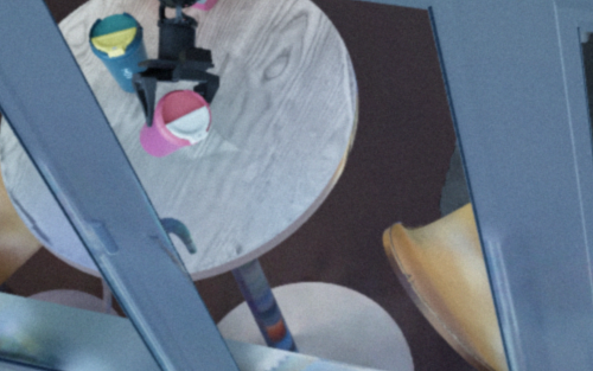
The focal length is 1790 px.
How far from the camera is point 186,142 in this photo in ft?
8.884

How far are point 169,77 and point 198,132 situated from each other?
0.121 metres

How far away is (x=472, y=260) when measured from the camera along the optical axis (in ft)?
9.957

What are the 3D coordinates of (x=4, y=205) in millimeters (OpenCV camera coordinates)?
(-557, 38, 3419)

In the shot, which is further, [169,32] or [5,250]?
[5,250]

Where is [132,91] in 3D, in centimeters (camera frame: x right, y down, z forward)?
(-27.0, -15.4, 295.2)

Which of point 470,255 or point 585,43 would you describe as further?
point 585,43

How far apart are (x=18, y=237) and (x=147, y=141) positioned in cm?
68.6

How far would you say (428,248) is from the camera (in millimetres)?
3051

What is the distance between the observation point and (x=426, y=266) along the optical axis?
300.8cm

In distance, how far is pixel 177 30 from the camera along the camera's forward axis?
2.736m

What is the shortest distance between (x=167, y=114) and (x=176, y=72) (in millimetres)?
71

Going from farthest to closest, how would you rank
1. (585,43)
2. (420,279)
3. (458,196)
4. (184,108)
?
(458,196) > (585,43) > (420,279) > (184,108)

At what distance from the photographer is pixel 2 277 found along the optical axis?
3.342 meters

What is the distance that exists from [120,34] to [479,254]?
2.344 feet

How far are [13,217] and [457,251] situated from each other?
34.83 inches

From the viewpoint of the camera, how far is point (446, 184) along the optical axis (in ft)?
12.203

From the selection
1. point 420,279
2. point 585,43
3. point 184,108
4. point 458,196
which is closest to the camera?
point 184,108

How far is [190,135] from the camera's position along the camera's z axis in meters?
2.695

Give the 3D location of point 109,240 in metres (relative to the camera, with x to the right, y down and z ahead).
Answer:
(-0.236, 0.069, 2.270)

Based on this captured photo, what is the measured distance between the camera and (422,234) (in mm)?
3070

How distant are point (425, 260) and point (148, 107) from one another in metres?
0.586
